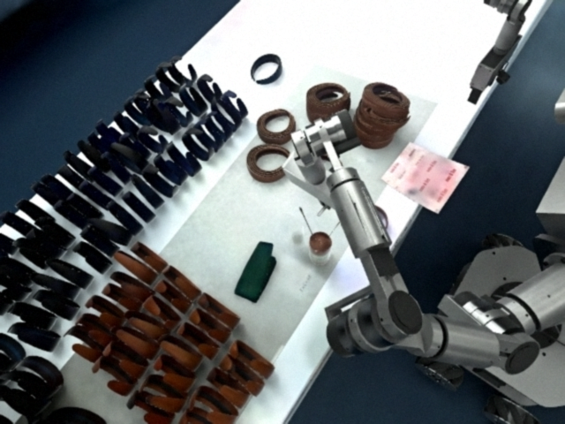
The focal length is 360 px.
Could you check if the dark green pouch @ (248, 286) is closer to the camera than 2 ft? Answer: no
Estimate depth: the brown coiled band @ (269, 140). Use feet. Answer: 4.3 ft
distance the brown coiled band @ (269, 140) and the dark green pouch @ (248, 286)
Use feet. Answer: 1.7 ft
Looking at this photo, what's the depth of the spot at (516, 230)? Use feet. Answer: 6.1 ft
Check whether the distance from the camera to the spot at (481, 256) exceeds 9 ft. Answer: no
